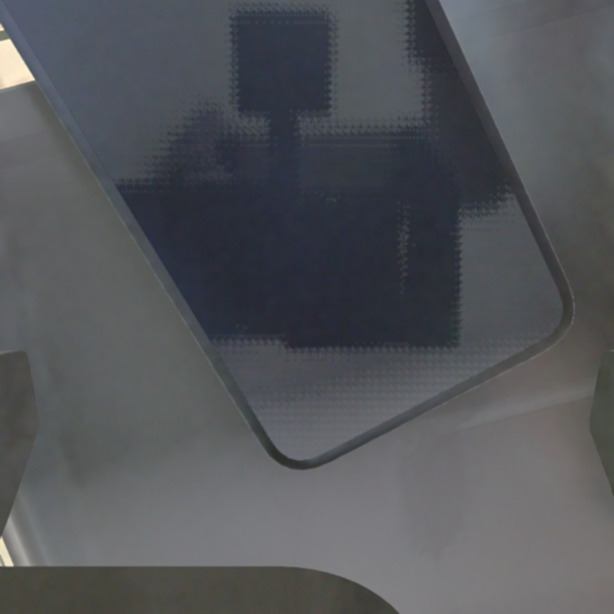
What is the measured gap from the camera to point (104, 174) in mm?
145

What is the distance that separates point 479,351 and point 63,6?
0.12 meters

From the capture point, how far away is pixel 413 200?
0.15m

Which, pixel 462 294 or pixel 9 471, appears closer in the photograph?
pixel 9 471

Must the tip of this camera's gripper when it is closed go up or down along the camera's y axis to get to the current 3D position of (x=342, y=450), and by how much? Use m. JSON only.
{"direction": "down", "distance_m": 0.021}

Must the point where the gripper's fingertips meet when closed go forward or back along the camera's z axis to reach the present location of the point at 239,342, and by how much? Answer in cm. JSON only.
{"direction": "forward", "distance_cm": 4.6}

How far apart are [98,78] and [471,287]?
9.2cm

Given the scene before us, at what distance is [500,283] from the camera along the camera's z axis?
15.3 centimetres

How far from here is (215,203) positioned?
0.15 meters

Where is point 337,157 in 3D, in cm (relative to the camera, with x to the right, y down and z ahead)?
(0.6, -3.2, 14.5)

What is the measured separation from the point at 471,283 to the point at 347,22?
62 millimetres

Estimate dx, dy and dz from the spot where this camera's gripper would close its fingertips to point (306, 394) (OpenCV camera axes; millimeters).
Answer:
(-1, 8, 50)

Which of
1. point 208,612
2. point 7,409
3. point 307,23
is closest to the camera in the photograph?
point 208,612

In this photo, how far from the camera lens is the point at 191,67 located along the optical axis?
140mm

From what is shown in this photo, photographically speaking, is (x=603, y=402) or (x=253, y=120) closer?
(x=603, y=402)

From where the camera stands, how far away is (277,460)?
0.533 ft

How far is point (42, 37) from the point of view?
0.14 m

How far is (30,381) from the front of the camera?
0.11 metres

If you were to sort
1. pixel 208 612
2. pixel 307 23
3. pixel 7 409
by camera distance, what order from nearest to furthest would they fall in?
1. pixel 208 612
2. pixel 7 409
3. pixel 307 23

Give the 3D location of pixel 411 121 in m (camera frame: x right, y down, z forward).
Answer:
(0.022, -0.040, 0.144)

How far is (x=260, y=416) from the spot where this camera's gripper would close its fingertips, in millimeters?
54

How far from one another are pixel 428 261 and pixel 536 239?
25 millimetres

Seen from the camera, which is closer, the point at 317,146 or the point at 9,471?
the point at 9,471

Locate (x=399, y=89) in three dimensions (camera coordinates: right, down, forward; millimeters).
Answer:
(20, -46, 142)

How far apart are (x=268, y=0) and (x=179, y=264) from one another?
5.8 centimetres

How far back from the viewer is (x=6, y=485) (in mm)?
98

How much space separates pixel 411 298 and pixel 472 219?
2.2 centimetres
